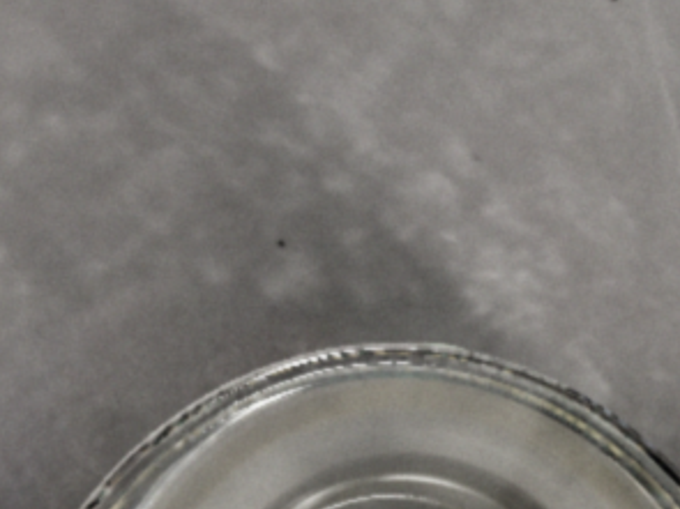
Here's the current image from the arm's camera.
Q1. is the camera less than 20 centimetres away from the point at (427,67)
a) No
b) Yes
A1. a

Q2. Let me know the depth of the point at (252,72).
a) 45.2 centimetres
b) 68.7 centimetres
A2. a

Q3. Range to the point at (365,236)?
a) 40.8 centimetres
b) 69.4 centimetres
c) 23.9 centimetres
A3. a

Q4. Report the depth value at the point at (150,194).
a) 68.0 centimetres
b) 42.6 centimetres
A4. b

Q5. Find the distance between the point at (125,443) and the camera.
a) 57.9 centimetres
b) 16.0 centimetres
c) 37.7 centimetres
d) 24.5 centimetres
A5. c

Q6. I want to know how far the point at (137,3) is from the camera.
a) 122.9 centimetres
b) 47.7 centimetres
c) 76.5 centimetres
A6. b

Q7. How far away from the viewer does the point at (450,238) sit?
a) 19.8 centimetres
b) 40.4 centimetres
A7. b

